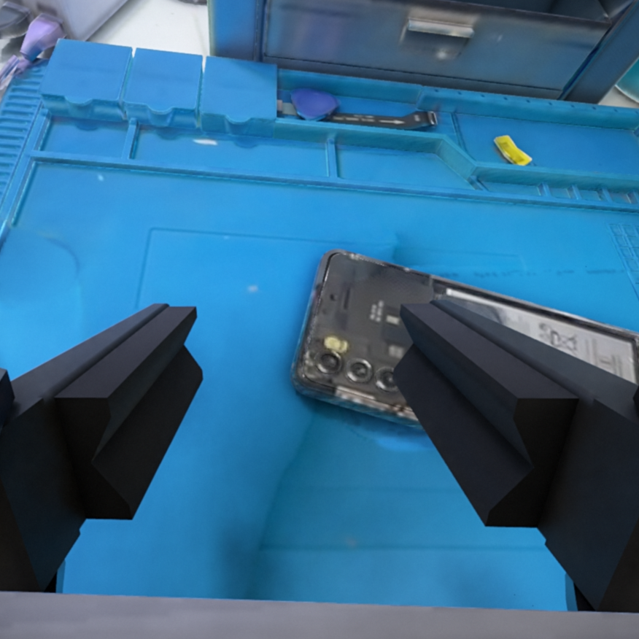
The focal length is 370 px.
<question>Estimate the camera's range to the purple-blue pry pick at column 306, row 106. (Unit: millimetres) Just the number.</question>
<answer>240</answer>
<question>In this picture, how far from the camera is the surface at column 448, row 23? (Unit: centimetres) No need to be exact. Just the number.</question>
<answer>24</answer>
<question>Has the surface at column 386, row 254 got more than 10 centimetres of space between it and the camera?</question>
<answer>yes</answer>
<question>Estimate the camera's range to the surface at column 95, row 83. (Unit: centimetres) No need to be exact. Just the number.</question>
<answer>20</answer>
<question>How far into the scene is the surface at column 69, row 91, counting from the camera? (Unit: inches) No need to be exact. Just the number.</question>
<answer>8</answer>
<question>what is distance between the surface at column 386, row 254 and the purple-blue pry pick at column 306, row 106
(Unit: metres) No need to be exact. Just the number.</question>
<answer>0.11</answer>
